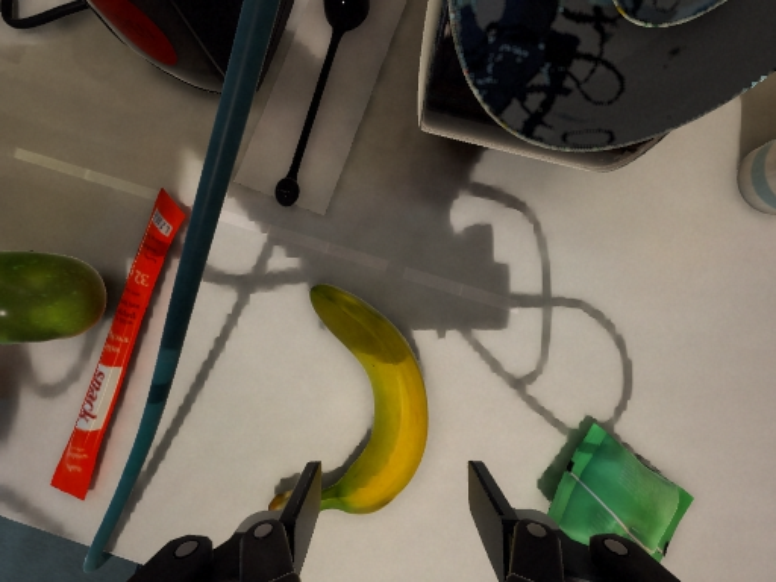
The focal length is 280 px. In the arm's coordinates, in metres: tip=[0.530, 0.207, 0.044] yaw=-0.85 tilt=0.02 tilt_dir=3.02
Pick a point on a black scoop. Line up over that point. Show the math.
Black scoop: pixel (344, 17)
Going straight down, the gripper lands at: (393, 416)
Error right in the image ≈ -0.042 m
Error up in the image ≈ 0.318 m
Image right, in the arm's axes = (cos(yaw), sin(yaw)) = (cos(-0.85), sin(-0.85)) = (0.660, -0.751)
Image up, in the arm's axes = (-sin(yaw), cos(yaw)) = (0.751, 0.660)
Move = error right * image right + error up * image up = -0.042 * (0.660, -0.751) + 0.318 * (0.751, 0.660) = (0.211, 0.241) m
Goal = tip + move = (0.530, 0.207) + (0.211, 0.241) = (0.741, 0.448) m
Length of the move = sqrt(0.211^2 + 0.241^2) = 0.320 m
Lined up to begin with (within 0.02 m)? 0.320 >= 0.02, so no
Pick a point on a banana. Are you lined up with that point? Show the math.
Banana: pixel (397, 390)
Going straight down, the gripper lands at: (393, 416)
Error right in the image ≈ 0.002 m
Error up in the image ≈ 0.019 m
Image right, in the arm's axes = (cos(yaw), sin(yaw)) = (cos(-0.85), sin(-0.85)) = (0.660, -0.751)
Image up, in the arm's axes = (-sin(yaw), cos(yaw)) = (0.751, 0.660)
Move = error right * image right + error up * image up = 0.002 * (0.660, -0.751) + 0.019 * (0.751, 0.660) = (0.016, 0.011) m
Goal = tip + move = (0.530, 0.207) + (0.016, 0.011) = (0.546, 0.218) m
Length of the move = sqrt(0.016^2 + 0.011^2) = 0.019 m
Lined up (within 0.02 m)? 0.019 < 0.02, so yes
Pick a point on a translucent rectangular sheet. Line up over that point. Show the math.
Translucent rectangular sheet: pixel (352, 71)
Going straight down, the gripper lands at: (393, 416)
Error right in the image ≈ -0.037 m
Error up in the image ≈ 0.280 m
Image right, in the arm's axes = (cos(yaw), sin(yaw)) = (cos(-0.85), sin(-0.85)) = (0.660, -0.751)
Image up, in the arm's axes = (-sin(yaw), cos(yaw)) = (0.751, 0.660)
Move = error right * image right + error up * image up = -0.037 * (0.660, -0.751) + 0.280 * (0.751, 0.660) = (0.186, 0.213) m
Goal = tip + move = (0.530, 0.207) + (0.186, 0.213) = (0.716, 0.420) m
Length of the move = sqrt(0.186^2 + 0.213^2) = 0.283 m
Lined up to begin with (within 0.02 m)? 0.283 >= 0.02, so no
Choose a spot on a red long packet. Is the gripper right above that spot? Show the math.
Red long packet: pixel (156, 249)
Going straight down, the gripper lands at: (393, 416)
Error right in the image ≈ -0.191 m
Error up in the image ≈ 0.123 m
Image right, in the arm's axes = (cos(yaw), sin(yaw)) = (cos(-0.85), sin(-0.85)) = (0.660, -0.751)
Image up, in the arm's axes = (-sin(yaw), cos(yaw)) = (0.751, 0.660)
Move = error right * image right + error up * image up = -0.191 * (0.660, -0.751) + 0.123 * (0.751, 0.660) = (-0.034, 0.225) m
Goal = tip + move = (0.530, 0.207) + (-0.034, 0.225) = (0.496, 0.432) m
Length of the move = sqrt((-0.034)^2 + 0.225^2) = 0.228 m
Lined up (within 0.02 m)? 0.228 >= 0.02, so no
